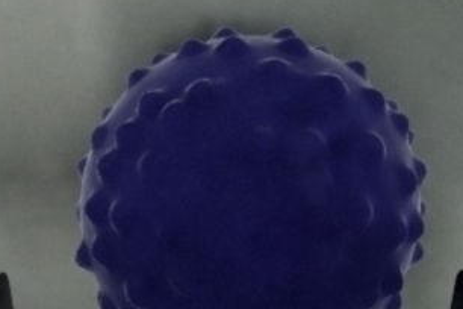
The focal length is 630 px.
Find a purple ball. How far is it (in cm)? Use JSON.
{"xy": [257, 203], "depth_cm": 11.7}
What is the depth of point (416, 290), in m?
0.218
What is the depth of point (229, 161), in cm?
11.7
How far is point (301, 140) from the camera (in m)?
0.117
